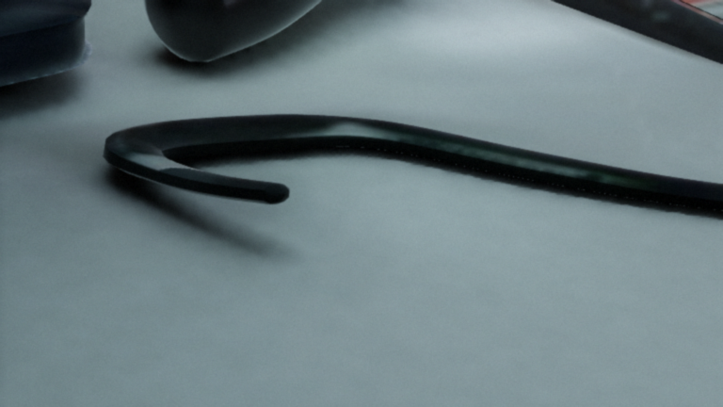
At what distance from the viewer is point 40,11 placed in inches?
11.08

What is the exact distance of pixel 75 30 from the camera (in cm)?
28.7

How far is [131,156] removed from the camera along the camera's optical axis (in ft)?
0.82

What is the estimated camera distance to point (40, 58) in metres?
0.28

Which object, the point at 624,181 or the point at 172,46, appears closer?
the point at 624,181

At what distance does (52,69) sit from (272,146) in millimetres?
51

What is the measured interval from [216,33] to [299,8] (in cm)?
2.7

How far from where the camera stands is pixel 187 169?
0.805 ft

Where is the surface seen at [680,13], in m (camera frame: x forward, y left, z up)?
(0.428, -0.100, 0.060)

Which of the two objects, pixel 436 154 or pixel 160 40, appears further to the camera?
pixel 160 40

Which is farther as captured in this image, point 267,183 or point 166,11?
point 166,11

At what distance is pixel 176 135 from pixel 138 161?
0.65 inches

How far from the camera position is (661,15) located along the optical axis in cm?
42.4

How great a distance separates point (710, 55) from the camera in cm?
40.1

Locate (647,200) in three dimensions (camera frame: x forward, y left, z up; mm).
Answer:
(267, -56, 1)

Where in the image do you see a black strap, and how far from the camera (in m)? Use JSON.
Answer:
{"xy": [154, 150], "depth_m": 0.256}

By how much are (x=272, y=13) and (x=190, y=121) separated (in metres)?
0.05

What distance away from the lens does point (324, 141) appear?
0.904 ft
